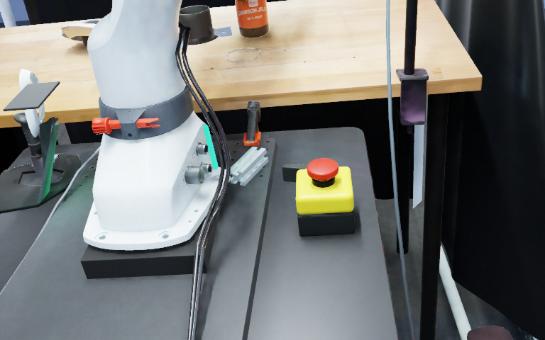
**Question:** What's the length of the vector from the surface at 292,312 to the surface at 535,314?
A) 95.5 centimetres B) 407.4 centimetres C) 197.3 centimetres D) 841.4 centimetres
**Answer:** A) 95.5 centimetres

**Question:** is the surface at 490,61 behind the surface at 366,299 depth-wise
A) No B) Yes
**Answer:** B) Yes

**Question:** Could you estimate how far the surface at 535,314 is from the camera?
A) 138.0 centimetres B) 270.5 centimetres C) 70.4 centimetres D) 35.9 centimetres
**Answer:** A) 138.0 centimetres

